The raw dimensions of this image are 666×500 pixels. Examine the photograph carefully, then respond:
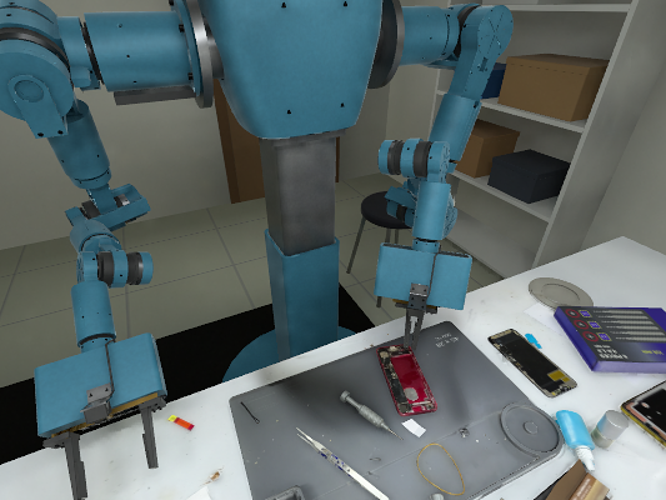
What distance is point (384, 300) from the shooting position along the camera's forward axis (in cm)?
193.7

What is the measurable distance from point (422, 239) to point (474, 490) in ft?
1.16

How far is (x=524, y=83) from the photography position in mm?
1676

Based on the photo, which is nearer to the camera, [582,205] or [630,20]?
[630,20]

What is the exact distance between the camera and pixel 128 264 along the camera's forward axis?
0.59 meters

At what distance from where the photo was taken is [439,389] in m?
0.63

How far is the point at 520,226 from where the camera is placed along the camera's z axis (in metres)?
2.23

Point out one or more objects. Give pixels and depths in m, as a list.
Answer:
- black phone screen (505, 343): 0.719 m
- purple box (627, 331): 0.709 m
- grey repair mat (439, 350): 0.701 m
- red smartphone (402, 374): 0.652 m

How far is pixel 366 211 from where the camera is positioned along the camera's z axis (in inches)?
69.15

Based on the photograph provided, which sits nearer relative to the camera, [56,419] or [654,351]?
[56,419]

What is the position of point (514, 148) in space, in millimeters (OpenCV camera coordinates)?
(1003, -565, 2091)

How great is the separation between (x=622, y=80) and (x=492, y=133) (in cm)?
65.6

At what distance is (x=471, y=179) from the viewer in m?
2.06

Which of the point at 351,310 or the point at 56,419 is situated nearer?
the point at 56,419

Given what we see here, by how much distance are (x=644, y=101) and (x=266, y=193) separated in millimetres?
1640

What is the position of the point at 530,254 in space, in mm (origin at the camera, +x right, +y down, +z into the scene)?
(1133, 25, 2169)

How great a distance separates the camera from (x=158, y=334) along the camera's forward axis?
5.646 ft

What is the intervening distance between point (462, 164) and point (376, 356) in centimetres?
171.3
